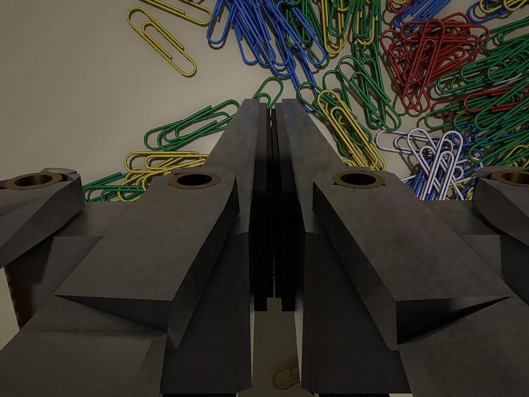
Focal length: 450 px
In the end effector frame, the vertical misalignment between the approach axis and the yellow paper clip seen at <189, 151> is 1.1 cm down.
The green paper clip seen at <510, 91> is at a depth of 15.2 cm.
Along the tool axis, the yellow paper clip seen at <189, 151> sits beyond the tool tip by 2.2 cm.
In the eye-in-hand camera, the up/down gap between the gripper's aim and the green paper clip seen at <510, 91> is 1.0 cm up.
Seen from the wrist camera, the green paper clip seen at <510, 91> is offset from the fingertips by 8.0 cm right.
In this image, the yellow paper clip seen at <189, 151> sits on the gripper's left.
